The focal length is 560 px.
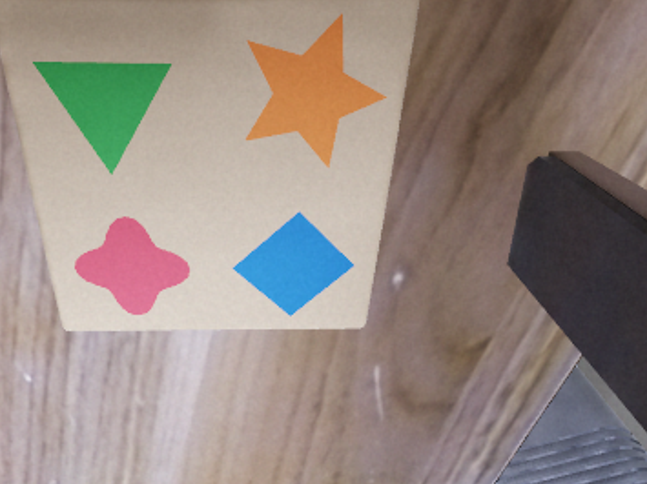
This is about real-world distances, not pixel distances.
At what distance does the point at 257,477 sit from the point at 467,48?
140 mm

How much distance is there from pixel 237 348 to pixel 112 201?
0.285 feet

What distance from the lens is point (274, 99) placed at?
0.229 ft

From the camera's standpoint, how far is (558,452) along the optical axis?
2.952ft

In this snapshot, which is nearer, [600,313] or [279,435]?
[600,313]

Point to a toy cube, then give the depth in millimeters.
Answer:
(210, 206), 76 millimeters

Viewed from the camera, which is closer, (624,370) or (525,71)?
(624,370)

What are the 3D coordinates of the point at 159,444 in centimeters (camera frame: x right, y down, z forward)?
(-5.2, 6.3, 16.6)

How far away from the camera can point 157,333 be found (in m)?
0.146

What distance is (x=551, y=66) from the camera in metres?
0.129

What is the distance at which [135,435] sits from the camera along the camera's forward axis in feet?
0.533

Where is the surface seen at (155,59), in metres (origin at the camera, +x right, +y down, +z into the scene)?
(-0.020, -0.022, 0.065)

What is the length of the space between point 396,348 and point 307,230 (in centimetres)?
9.0

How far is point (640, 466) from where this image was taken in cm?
85.4

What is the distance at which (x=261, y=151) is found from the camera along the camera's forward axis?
7.3 centimetres

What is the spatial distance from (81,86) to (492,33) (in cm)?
8.9

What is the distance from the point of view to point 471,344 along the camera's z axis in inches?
6.48

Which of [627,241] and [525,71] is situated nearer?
[627,241]
